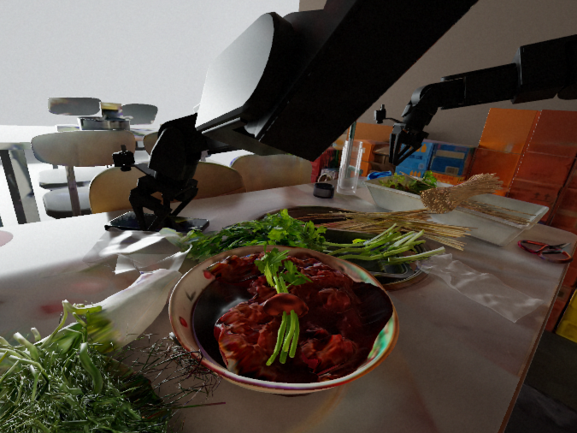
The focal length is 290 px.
Tell me the distance from the viewpoint to the round cream dish at x=186, y=298. Tell me briefly.
It's about 31.4 centimetres away.
From the camera's viewpoint, is the crumpled translucent sheet at x=142, y=253 closer in than the spot at pixel x=488, y=225? Return a boolean.
True
What is the direct line distance between the crumpled translucent sheet at x=142, y=253 and the spot at pixel x=365, y=361? Tell me briefly.
That's roughly 30.7 centimetres.
Is it the spot at pixel x=437, y=254 or the spot at pixel x=341, y=241 that's farther from the camera? Tell me briefly.
The spot at pixel x=341, y=241 is further.
